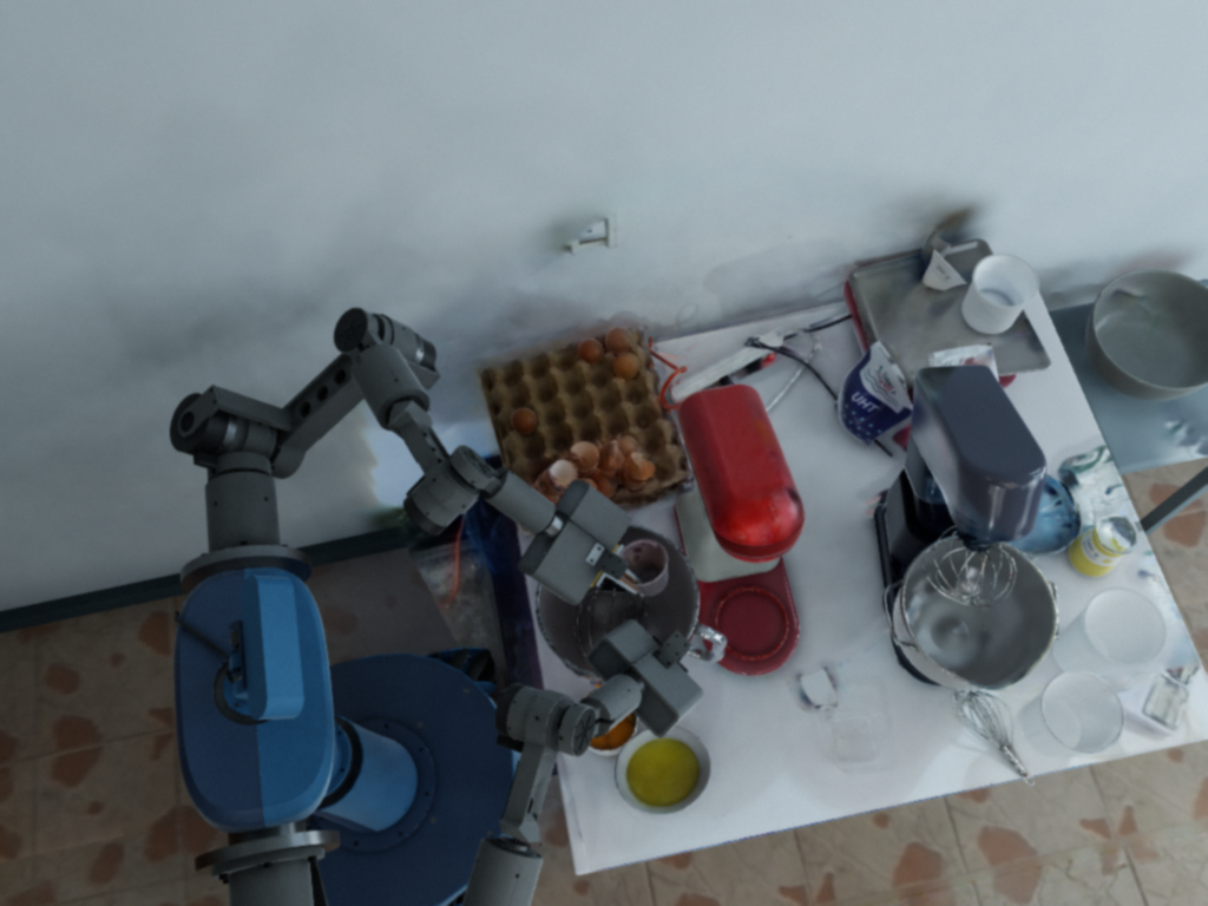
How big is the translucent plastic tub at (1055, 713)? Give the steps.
True span ≈ 15.1 cm
Edges: (1020, 718), (1122, 707)
Apparent span = √((1122 − 1020)² + (718 − 707)²) = 103 px
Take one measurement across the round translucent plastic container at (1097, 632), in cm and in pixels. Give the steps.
True span ≈ 11.4 cm
Edges: (1098, 592), (1117, 671)
Apparent span = √((1117 − 1098)² + (671 − 592)²) = 81 px
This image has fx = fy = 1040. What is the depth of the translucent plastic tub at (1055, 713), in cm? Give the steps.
Distance from the camera = focal length × true span ÷ apparent span = 1040 × 15.1 ÷ 103 = 152.5 cm
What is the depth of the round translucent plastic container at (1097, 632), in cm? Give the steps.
Distance from the camera = focal length × true span ÷ apparent span = 1040 × 11.4 ÷ 81 = 146.4 cm
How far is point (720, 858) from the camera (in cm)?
223.0
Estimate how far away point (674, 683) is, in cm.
130.3
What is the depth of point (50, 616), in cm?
247.6
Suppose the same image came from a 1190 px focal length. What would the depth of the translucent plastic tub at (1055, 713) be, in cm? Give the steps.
Distance from the camera = focal length × true span ÷ apparent span = 1190 × 15.1 ÷ 103 = 174.5 cm
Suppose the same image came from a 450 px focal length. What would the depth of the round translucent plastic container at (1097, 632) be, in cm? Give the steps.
Distance from the camera = focal length × true span ÷ apparent span = 450 × 11.4 ÷ 81 = 63.3 cm
